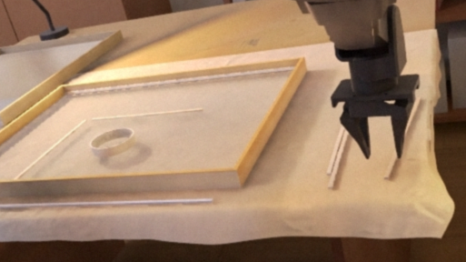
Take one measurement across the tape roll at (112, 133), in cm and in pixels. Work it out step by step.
Actual span ≈ 7.9 cm
Edge pixels: (91, 149), (135, 135)
Span in the image = √((135 − 91)² + (149 − 135)²) = 46 px
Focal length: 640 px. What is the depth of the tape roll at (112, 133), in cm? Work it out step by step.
Depth = focal length × actual span ÷ span in the image = 640 × 7.9 ÷ 46 = 109.9 cm
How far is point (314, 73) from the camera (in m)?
1.283
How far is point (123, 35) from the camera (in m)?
1.956
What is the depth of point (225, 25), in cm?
178.9
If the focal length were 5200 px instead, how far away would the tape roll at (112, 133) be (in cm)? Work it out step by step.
Depth = focal length × actual span ÷ span in the image = 5200 × 7.9 ÷ 46 = 893.0 cm
